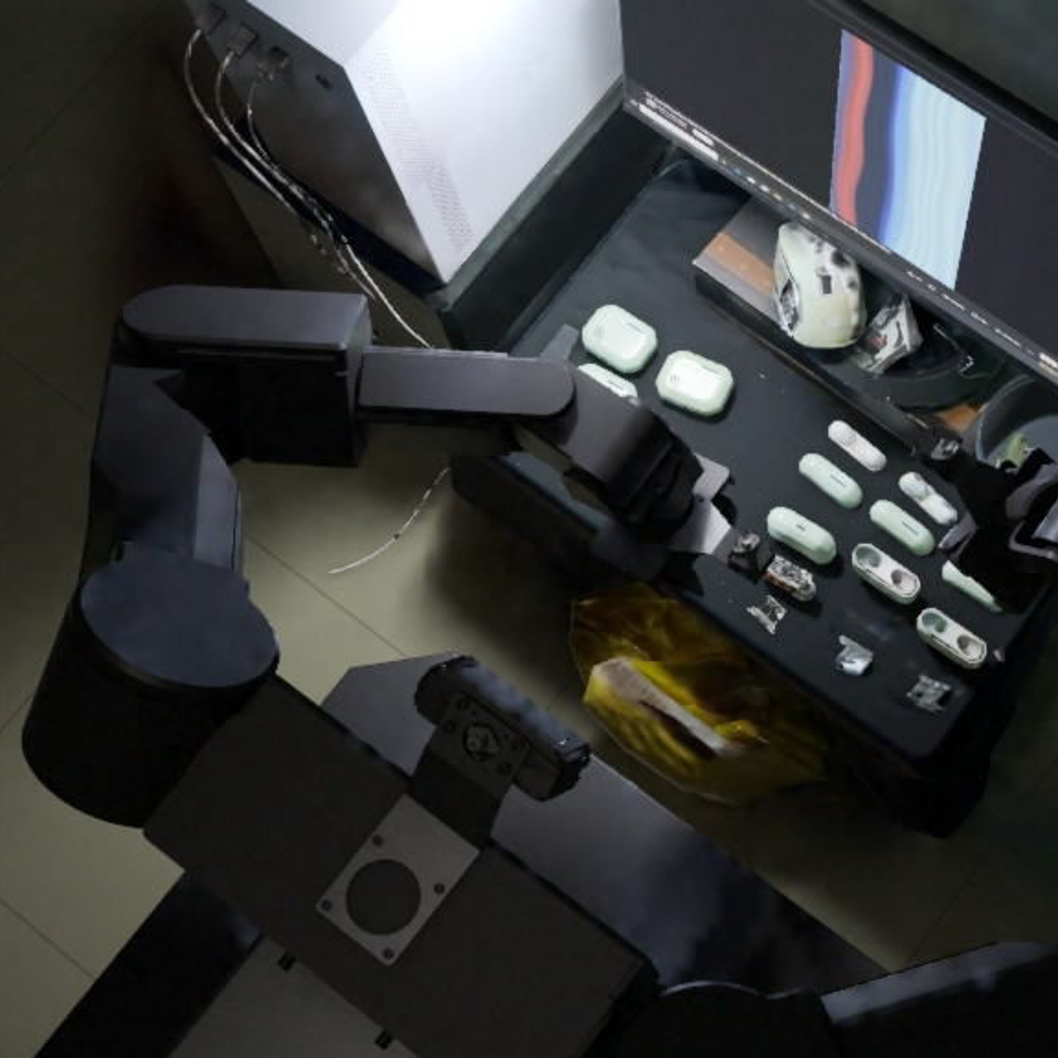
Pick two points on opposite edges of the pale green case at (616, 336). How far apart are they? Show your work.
True size ~ 5.9 cm
Opposite edges: (590, 319), (648, 358)
Size in the image = sqrt((648 - 590)**2 + (358 - 319)**2) = 70 px
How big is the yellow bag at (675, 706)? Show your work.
True size ~ 21.1 cm
Opposite edges: (602, 663), (800, 782)
Size in the image = sqrt((800 - 602)**2 + (782 - 663)**2) = 231 px
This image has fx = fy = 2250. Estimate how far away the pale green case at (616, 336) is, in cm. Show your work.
Depth = focal length * true size / size in the image = 2250 * 5.9 / 70 = 189.6 cm
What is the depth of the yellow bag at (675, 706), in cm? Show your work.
Depth = focal length * true size / size in the image = 2250 * 21.1 / 231 = 205.5 cm
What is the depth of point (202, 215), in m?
2.270
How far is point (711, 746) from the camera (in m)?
1.918
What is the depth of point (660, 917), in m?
1.771
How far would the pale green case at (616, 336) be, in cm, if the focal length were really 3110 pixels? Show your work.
Depth = focal length * true size / size in the image = 3110 * 5.9 / 70 = 262.1 cm
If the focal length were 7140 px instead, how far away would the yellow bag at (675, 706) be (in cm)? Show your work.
Depth = focal length * true size / size in the image = 7140 * 21.1 / 231 = 652.2 cm
